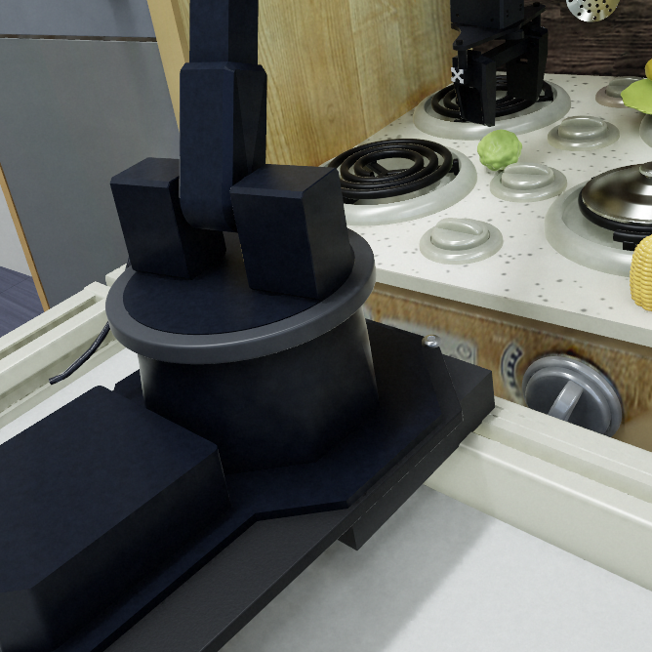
The silver pot lid seen at (x=631, y=185) is how far from the spot at pixel (x=227, y=37)?
Answer: ~0.322 m
Depth reading at the silver pot lid seen at (x=631, y=185)?
Answer: ~0.556 m
Give the depth of the spot at pixel (x=477, y=242) relative to the camera.
Answer: ~0.573 m
Find the depth of the spot at pixel (x=471, y=550).
Answer: ~0.403 m
distance from the spot at pixel (x=293, y=380) to the spot at pixel (x=638, y=35)?
Answer: ~0.599 m
How far off is the spot at pixel (x=293, y=380) from whoever took this picture?
Answer: ~0.350 m
Guess how far the spot at pixel (x=351, y=387) is from the lens.
Answer: ~0.372 m
